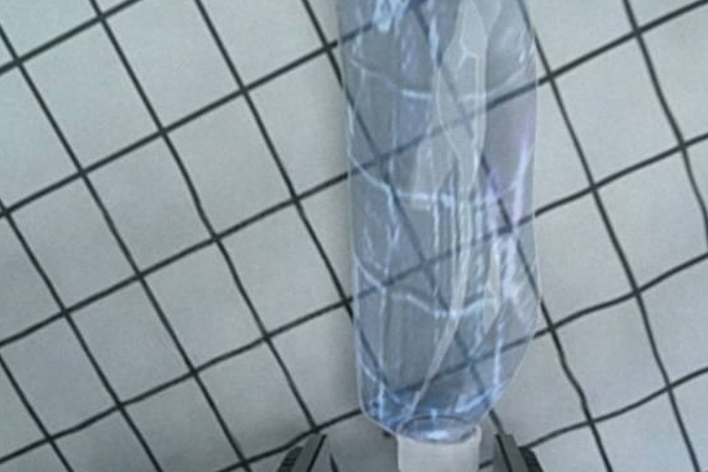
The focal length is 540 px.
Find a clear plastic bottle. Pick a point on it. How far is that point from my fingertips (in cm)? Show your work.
Where the fingertips would meet: at (411, 458), depth ≈ 21.2 cm
Clear plastic bottle: at (469, 61), depth ≈ 17.7 cm
Forward = object depth - fingertip depth = 17.7 - 21.2 = -3.5 cm
Right of the fingertips ≈ 1.9 cm
Down from the fingertips ≈ -13.8 cm
Total distance = √(forward² + right² + down²) = √((-3.5)² + 1.9² + (-13.8)²) = 14.4 cm
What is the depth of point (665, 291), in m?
0.23
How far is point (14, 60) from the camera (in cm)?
21.8
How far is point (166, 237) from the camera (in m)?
0.23
